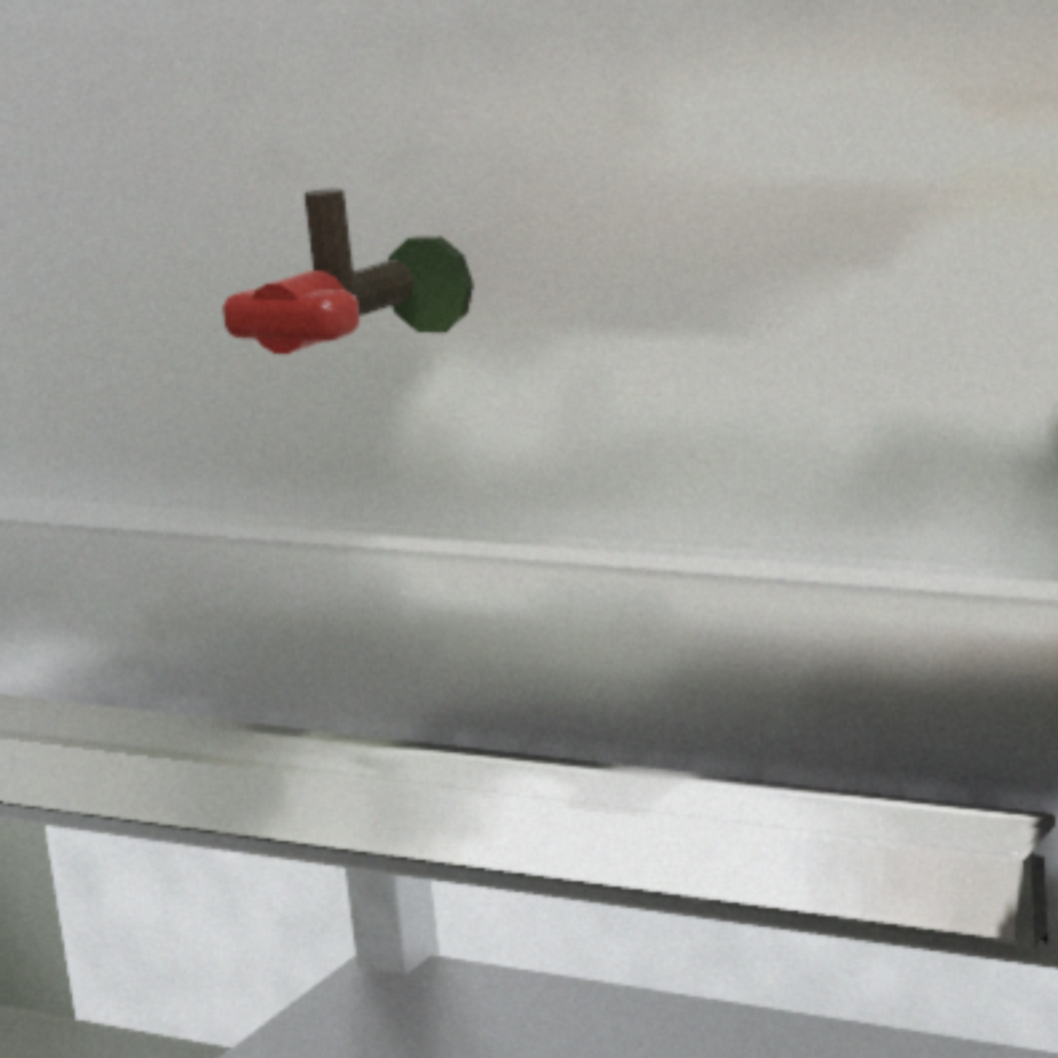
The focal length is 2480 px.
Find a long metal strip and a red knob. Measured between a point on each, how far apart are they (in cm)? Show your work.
Long metal strip: pixel (914, 855), depth ≈ 71.2 cm
Red knob: pixel (269, 317), depth ≈ 74.5 cm
Gap across the image ≈ 24.9 cm
Depth gap = 74.5 − 71.2 = 3.3 cm
Distance = √(gap across the image² + depth gap²) = √(24.9² + 3.3²) = 25.1 cm
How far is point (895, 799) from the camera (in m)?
0.742
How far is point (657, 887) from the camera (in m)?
0.752
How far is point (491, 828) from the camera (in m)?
0.774
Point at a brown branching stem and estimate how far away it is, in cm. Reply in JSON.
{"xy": [389, 279], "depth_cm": 78.7}
